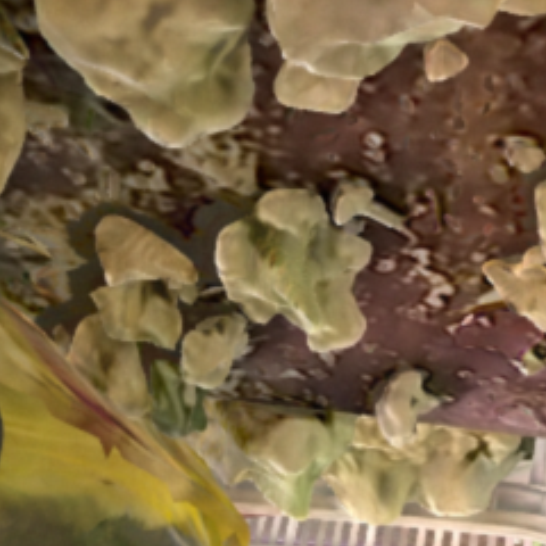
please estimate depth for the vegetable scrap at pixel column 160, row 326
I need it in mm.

about 400mm

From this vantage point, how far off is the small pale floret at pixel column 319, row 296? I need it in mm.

about 363mm

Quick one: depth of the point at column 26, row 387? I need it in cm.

about 34.2cm

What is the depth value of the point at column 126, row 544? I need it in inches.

about 21.4in

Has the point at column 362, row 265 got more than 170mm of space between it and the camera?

yes

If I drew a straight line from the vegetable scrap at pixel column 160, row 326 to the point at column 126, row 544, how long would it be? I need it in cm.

about 19.6cm

